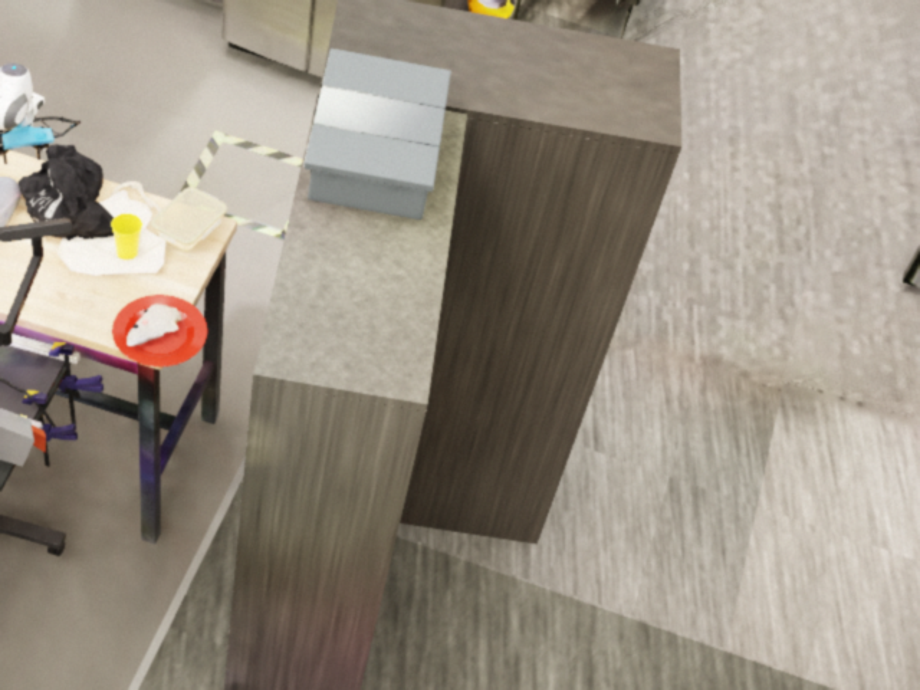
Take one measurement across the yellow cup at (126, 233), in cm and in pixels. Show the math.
True span ≈ 13.2 cm
Edges: (126, 214), (126, 260)
Apparent span = 260 − 214 = 46 px
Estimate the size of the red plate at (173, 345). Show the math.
True span ≈ 26.1 cm
Edges: (112, 330), (206, 330)
Apparent span = 206 − 112 = 94 px
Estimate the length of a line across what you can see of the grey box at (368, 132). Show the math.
True span ≈ 29.4 cm
Edges: (313, 122), (439, 146)
Apparent span = √((439 − 313)² + (146 − 122)²) = 128 px
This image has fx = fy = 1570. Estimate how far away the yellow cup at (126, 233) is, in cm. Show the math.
Depth = focal length × true span ÷ apparent span = 1570 × 13.2 ÷ 46 = 450.5 cm
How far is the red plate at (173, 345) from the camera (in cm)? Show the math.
Depth = focal length × true span ÷ apparent span = 1570 × 26.1 ÷ 94 = 435.9 cm
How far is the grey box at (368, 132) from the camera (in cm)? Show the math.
Depth = focal length × true span ÷ apparent span = 1570 × 29.4 ÷ 128 = 360.6 cm
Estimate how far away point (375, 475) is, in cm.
351.3
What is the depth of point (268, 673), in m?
4.267
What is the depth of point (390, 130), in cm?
362.6
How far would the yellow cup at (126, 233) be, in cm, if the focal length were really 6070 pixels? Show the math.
Depth = focal length × true span ÷ apparent span = 6070 × 13.2 ÷ 46 = 1741.8 cm
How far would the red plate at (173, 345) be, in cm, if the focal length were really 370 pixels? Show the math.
Depth = focal length × true span ÷ apparent span = 370 × 26.1 ÷ 94 = 102.7 cm
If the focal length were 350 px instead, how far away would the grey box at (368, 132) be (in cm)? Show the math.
Depth = focal length × true span ÷ apparent span = 350 × 29.4 ÷ 128 = 80.4 cm
